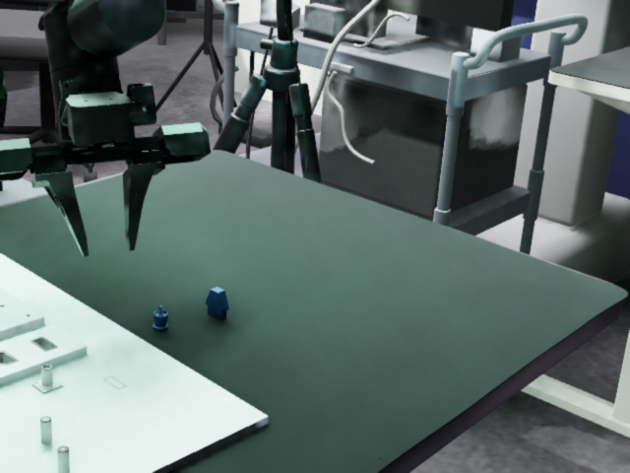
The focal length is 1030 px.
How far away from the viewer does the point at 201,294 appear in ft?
3.19

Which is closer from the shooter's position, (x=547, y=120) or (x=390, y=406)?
(x=390, y=406)

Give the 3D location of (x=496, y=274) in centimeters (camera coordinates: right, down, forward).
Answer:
(18.6, 3.9, 105.9)

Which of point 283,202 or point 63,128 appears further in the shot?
point 283,202

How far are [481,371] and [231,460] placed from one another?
0.813ft

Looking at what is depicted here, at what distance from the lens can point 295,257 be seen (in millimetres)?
1066

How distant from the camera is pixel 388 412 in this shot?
801 mm

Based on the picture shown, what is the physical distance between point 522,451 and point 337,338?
1.35 m

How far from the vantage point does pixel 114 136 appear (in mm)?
805

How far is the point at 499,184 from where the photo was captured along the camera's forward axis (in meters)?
2.26

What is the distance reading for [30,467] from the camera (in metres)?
0.69

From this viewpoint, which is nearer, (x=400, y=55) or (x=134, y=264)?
(x=134, y=264)

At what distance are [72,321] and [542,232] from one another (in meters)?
1.90

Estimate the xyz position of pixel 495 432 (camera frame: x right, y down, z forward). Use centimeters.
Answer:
(38.6, 41.8, 220.7)

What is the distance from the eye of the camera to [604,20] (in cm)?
244.6

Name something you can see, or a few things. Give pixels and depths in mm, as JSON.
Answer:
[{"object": "small blue cylindrical connector", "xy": [159, 319], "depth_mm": 892}, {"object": "blue small block", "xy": [216, 308], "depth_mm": 922}]

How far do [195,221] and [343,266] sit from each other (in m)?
0.19

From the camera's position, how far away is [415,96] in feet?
6.76
